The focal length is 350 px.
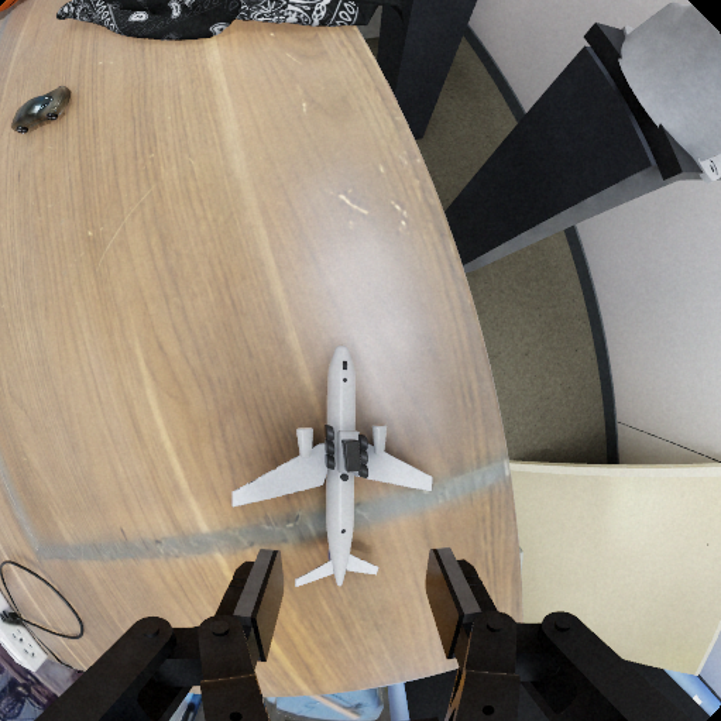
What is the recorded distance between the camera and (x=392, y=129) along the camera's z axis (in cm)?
19.3

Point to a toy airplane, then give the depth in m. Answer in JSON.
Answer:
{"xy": [349, 452], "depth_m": 0.179}

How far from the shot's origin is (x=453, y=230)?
76.4cm

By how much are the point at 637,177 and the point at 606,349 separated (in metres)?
1.01

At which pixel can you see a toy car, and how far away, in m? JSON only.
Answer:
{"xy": [58, 107], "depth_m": 0.166}

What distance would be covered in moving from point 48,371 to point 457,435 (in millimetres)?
314

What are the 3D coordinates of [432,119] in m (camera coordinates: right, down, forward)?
(0.264, -0.862, 1.014)

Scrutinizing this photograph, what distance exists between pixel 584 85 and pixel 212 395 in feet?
1.47

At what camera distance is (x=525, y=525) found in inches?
41.48

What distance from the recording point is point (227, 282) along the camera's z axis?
0.20 m

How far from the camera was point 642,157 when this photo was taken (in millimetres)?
207

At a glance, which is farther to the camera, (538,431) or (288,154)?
(538,431)

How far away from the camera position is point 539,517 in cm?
100.0

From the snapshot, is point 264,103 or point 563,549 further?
point 563,549

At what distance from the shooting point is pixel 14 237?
0.607 ft

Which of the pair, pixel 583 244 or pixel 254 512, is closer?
pixel 254 512

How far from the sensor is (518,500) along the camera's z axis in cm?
106.5

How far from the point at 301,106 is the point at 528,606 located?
65.58 inches

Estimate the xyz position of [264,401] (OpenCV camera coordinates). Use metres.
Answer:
(-0.059, 0.025, 0.205)
